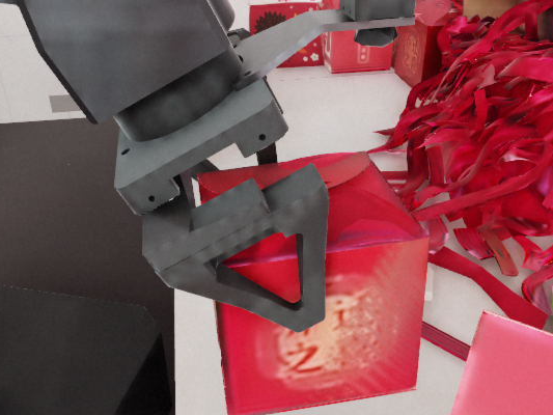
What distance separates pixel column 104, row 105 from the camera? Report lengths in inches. 8.0 inches.
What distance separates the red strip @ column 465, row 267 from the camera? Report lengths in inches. 18.1 inches.
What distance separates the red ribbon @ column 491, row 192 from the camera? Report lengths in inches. 19.5 inches.
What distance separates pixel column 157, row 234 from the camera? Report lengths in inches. 8.1 inches.
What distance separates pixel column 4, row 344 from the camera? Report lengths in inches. 43.4 inches.
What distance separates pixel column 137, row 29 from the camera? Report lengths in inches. 7.6 inches.
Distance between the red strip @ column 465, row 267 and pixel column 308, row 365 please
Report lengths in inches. 9.0 inches.
